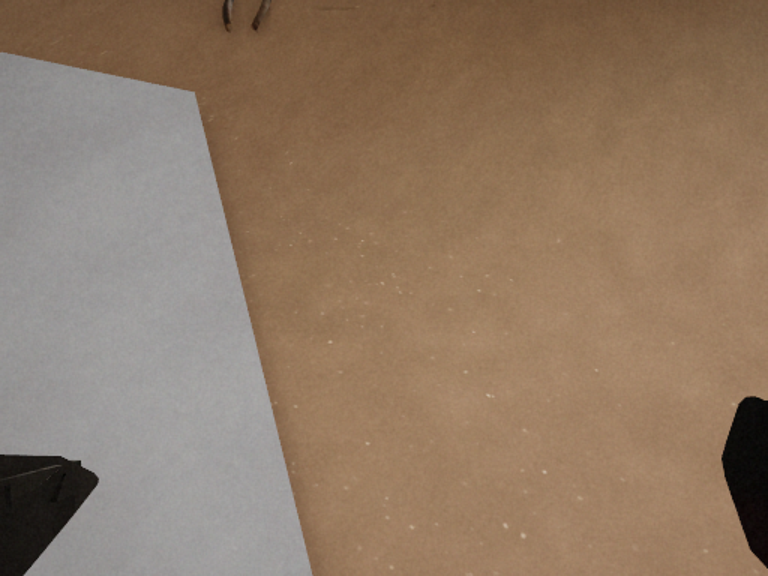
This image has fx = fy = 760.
Q: How far from the tips of my gripper is the surface at (159, 381), in m?
A: 0.360
Q: Tell me how much farther the gripper must advance to line up with the surface at (176, 491). Give it in m.
A: 0.270
Q: State the lateral offset of the surface at (176, 491) with respect to the gripper tips. Give it in m. Use signs: + is right.
A: -0.105
